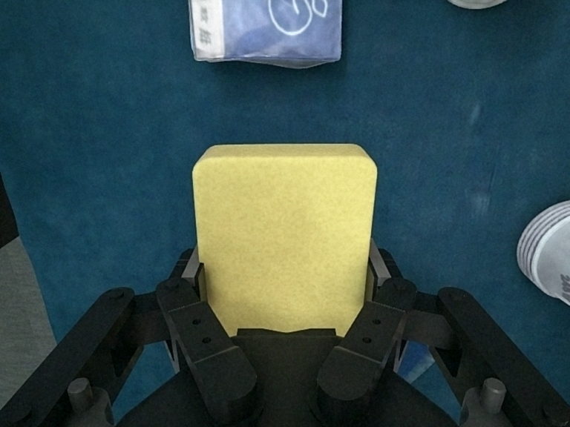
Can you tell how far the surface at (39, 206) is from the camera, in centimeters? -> Roughly 27.5 centimeters from the viewpoint.
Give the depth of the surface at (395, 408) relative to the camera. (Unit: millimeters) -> The camera is 90 millimeters from the surface at (395, 408).
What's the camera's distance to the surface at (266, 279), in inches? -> The depth is 6.2 inches.
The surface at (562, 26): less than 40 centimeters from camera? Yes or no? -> yes
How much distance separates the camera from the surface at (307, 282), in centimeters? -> It's 15.7 centimeters away.
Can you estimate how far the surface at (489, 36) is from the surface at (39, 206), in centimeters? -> I get 32.7 centimeters.
